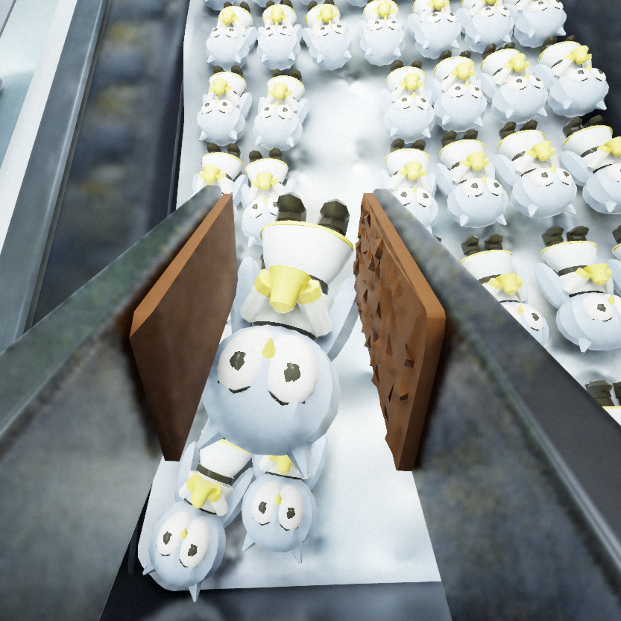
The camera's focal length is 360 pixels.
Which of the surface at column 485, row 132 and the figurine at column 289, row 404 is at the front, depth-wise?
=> the figurine at column 289, row 404
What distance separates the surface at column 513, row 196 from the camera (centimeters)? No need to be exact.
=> 19 centimeters
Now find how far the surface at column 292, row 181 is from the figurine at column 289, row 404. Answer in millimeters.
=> 156 millimeters
